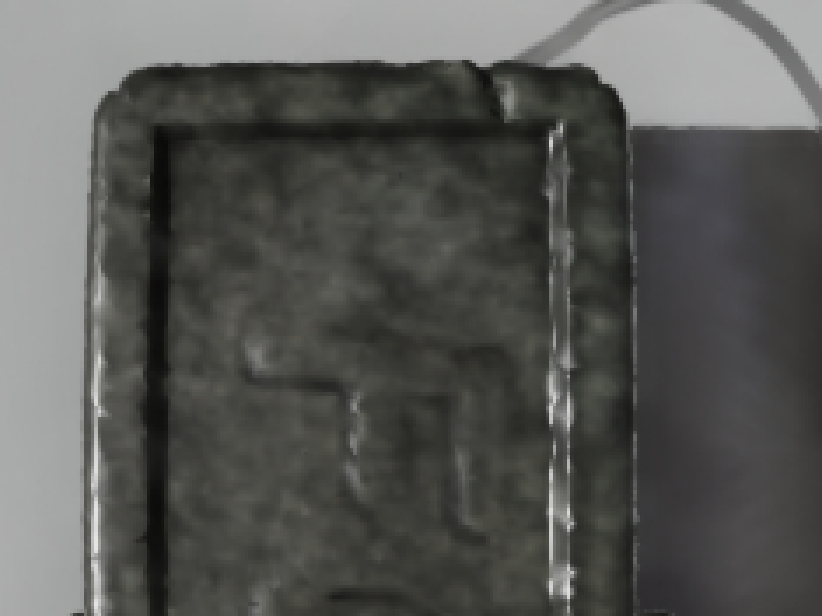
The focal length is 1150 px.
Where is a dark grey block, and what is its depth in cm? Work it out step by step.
Pixel: (407, 414)
Endpoints: (84, 574), (636, 574)
Span in the image = 636 − 84 = 552 px
Real span ≈ 4.9 cm
Distance = focal length × real span ÷ span in the image = 1150 × 4.9 ÷ 552 = 10.2 cm
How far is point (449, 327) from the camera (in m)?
0.101
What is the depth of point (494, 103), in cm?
10.4
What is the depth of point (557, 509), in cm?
9.8
